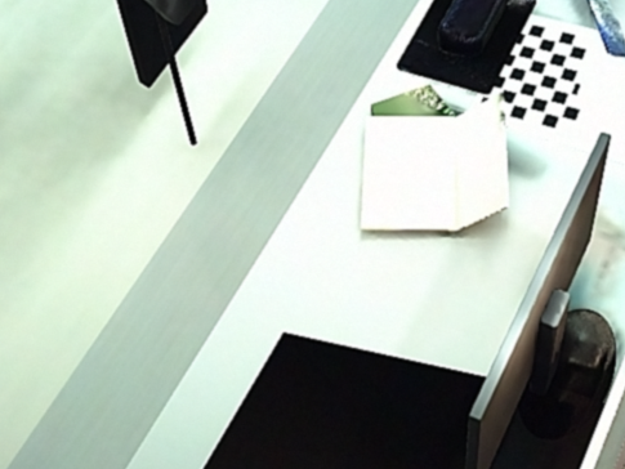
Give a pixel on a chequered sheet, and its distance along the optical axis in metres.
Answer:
(556, 88), 2.390 metres

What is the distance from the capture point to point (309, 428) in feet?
6.530

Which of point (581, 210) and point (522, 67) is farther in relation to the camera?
point (522, 67)

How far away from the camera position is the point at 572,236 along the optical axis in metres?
1.836

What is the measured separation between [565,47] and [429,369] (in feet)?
2.754

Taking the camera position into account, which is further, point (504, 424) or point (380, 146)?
point (380, 146)

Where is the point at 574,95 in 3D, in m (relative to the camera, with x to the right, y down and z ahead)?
(0.548, -0.290, 2.374)

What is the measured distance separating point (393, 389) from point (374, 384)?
0.036 m

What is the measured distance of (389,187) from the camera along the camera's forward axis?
2248mm

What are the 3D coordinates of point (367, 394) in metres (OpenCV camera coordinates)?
(0.098, 0.284, 2.019)

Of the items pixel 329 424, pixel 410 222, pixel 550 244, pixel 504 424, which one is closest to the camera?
pixel 550 244

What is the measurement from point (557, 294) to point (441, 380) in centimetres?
30.5

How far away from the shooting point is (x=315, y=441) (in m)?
1.976

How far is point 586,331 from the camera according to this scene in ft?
6.739

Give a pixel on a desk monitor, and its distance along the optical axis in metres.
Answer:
[556, 360], 1.953 metres

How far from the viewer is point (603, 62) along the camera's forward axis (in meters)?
2.420

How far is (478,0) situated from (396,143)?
15.91 inches

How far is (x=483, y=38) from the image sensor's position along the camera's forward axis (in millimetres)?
2407

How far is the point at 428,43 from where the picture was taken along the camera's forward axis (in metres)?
2.475
